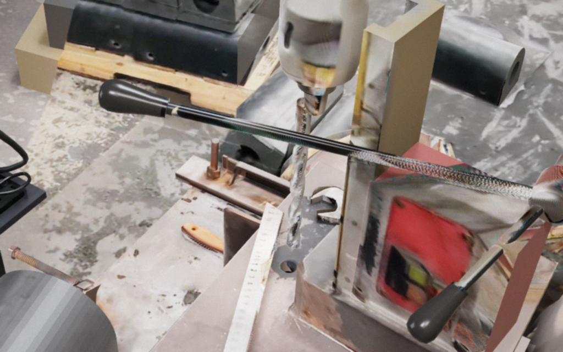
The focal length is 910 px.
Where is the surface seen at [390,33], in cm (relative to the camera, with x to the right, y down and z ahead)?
(8.9, -11.7, 74.8)

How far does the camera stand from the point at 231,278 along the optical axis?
105.7 cm

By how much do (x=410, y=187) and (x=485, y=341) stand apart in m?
0.168

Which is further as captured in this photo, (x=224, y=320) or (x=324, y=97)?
(x=224, y=320)

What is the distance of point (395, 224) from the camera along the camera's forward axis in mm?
853

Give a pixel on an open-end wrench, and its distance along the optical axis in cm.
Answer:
(335, 191), 115.9 cm

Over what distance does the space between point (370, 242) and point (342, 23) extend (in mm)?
220

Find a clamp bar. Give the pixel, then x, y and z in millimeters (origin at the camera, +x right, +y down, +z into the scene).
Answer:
(258, 194), at (-36, 29, 1392)

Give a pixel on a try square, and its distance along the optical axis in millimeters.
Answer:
[264,260], 1050 millimeters

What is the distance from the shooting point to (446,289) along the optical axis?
784 millimetres

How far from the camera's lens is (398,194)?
830mm

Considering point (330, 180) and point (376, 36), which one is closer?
point (376, 36)

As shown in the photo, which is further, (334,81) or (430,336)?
(334,81)

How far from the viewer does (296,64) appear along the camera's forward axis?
838 mm

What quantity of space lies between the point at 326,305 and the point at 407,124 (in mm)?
238

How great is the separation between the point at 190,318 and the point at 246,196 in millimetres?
401

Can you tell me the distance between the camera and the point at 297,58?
83.2cm

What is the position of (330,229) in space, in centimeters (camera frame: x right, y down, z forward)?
(6.0, 6.6, 112.3)

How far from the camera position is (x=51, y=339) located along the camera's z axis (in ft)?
3.355

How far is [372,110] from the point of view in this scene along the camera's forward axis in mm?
793
